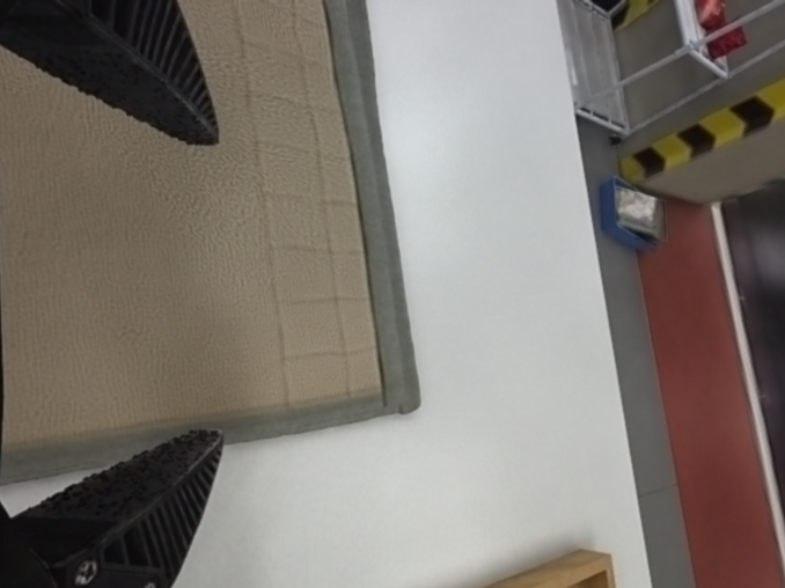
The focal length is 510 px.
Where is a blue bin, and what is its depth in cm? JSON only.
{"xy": [623, 219], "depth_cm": 196.6}
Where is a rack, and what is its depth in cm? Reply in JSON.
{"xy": [596, 96], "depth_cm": 176.6}
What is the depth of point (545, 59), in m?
0.464
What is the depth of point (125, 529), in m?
0.117
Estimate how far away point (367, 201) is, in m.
0.309
